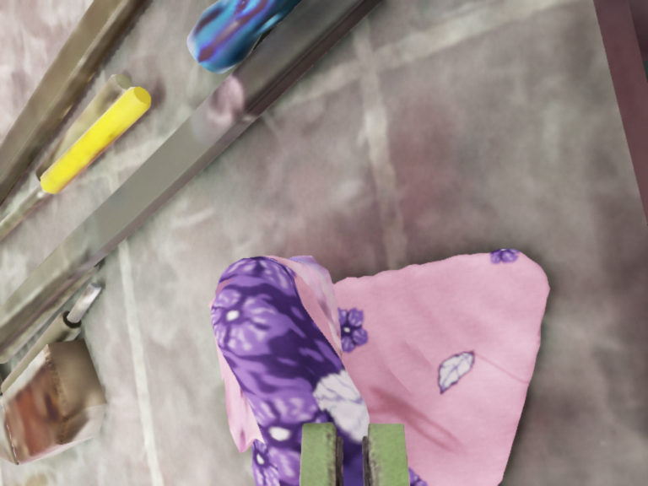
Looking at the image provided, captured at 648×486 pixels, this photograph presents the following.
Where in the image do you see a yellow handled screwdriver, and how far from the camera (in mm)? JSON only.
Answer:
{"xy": [115, 128], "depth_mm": 297}

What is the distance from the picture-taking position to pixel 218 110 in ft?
0.865

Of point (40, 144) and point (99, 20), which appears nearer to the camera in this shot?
point (99, 20)

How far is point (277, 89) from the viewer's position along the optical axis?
250 mm

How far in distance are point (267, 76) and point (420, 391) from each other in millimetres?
116

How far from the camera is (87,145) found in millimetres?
306

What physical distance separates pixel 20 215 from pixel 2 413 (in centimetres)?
9.6

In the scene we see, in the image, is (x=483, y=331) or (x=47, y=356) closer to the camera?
(x=483, y=331)

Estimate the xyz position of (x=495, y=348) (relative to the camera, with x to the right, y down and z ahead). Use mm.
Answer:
(48, 30, 205)

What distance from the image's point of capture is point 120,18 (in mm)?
300

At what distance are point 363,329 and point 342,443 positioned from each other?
83 mm

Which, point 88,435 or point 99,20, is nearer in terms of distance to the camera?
point 99,20

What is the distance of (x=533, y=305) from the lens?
20.0 cm

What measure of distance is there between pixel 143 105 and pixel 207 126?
38mm

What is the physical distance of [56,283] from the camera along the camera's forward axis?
32.8cm

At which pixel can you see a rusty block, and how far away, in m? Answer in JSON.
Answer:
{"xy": [63, 378], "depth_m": 0.325}

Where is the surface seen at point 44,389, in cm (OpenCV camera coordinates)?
(-12.5, 6.6, 32.8)

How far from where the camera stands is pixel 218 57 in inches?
10.03

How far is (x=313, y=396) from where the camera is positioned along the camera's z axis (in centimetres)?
15.1
